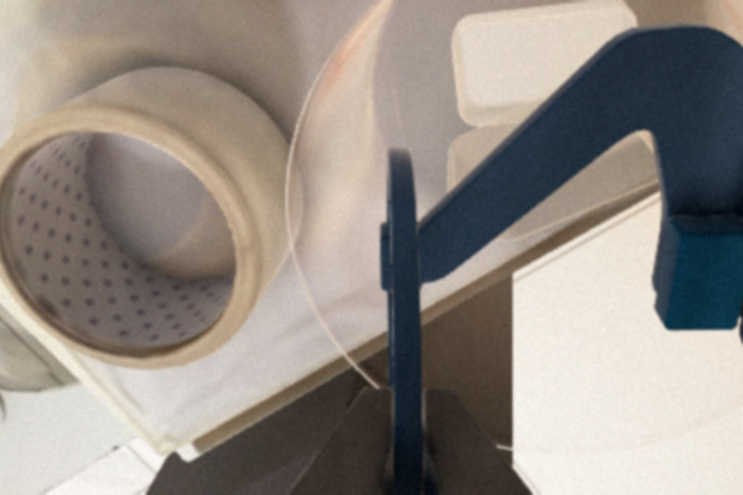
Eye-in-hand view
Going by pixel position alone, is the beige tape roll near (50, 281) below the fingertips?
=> no
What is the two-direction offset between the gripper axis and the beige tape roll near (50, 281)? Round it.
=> left: 12 centimetres / down: 6 centimetres
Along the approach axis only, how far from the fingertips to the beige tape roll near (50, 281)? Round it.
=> 15 centimetres
